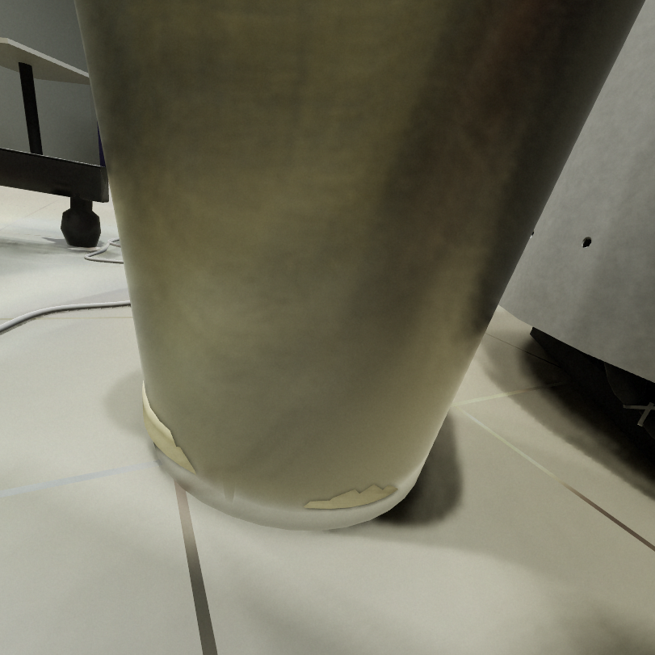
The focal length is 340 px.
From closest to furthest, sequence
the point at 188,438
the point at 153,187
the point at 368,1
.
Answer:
the point at 368,1, the point at 153,187, the point at 188,438

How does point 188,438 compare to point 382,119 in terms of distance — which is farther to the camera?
point 188,438

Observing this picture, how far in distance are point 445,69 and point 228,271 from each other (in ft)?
0.24

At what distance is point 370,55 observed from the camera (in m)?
0.08

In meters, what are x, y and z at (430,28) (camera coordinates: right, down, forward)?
(0.021, -0.062, 0.074)

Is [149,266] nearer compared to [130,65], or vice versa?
[130,65]

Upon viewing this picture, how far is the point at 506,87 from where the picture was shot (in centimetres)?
8.0

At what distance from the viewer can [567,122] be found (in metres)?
0.09

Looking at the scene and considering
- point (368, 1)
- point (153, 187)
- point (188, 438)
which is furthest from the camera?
point (188, 438)

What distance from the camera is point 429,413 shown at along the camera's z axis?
13.3cm

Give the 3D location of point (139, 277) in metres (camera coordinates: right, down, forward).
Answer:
(-0.068, -0.018, 0.121)

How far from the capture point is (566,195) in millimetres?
256

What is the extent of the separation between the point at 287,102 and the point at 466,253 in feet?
0.20

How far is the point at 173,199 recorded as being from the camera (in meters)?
0.10

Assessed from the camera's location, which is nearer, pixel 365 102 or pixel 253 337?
pixel 365 102

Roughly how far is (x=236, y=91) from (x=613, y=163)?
247mm

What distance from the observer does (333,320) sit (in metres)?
0.10

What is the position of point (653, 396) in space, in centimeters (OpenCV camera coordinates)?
(21.4, 4.6, 23.3)

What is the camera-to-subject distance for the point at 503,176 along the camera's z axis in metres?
0.09

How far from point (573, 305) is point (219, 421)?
9.46 inches

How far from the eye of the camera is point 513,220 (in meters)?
0.10

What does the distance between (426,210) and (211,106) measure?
0.06 meters
